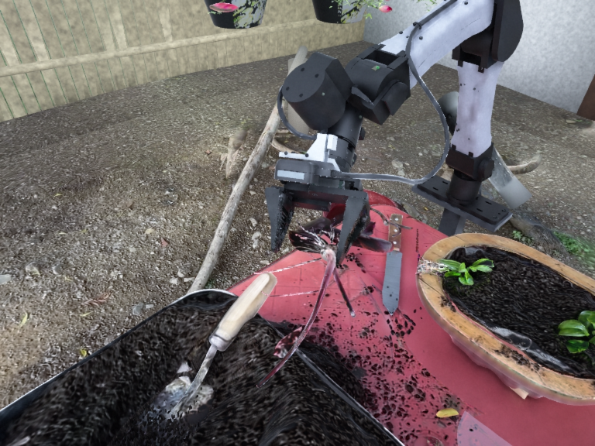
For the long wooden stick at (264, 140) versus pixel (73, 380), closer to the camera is pixel (73, 380).
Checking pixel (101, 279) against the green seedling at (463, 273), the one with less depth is the green seedling at (463, 273).
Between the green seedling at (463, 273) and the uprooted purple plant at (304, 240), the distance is 25.7 centimeters.
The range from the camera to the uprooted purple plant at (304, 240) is 51.7 centimeters.
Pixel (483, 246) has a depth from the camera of 65.4 centimeters.
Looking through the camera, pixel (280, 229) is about 51.5 centimeters away.
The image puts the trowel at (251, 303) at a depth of 52.6 centimeters.
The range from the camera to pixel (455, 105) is 208.9 centimeters.
